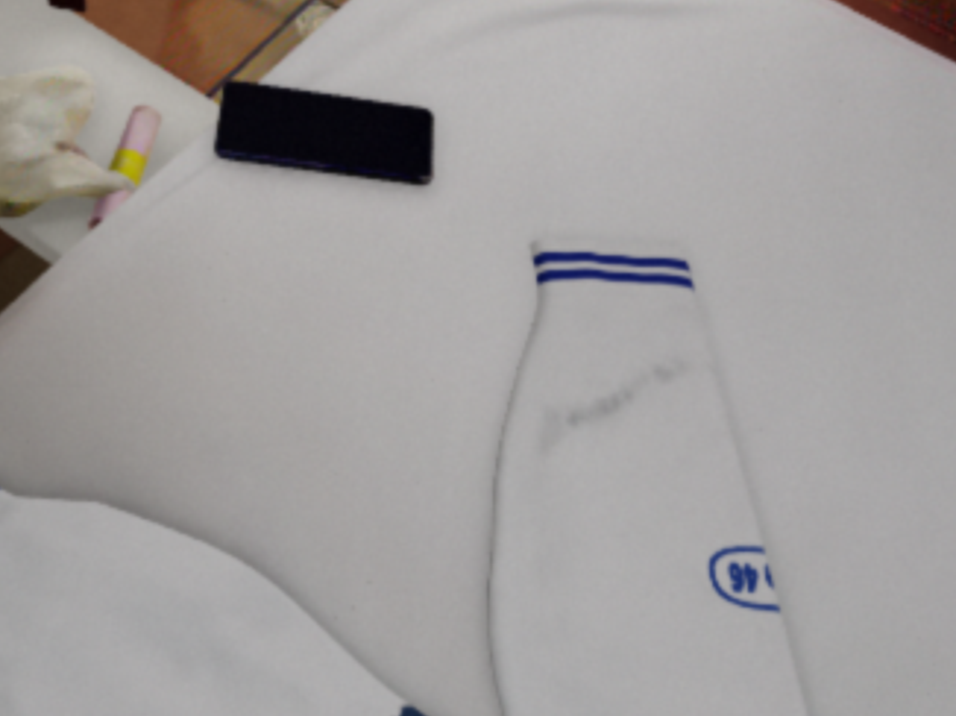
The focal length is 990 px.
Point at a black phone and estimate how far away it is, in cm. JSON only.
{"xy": [326, 133], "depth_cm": 71.4}
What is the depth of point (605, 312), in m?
0.659
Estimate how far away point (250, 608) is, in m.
0.524
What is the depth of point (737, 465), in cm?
62.1
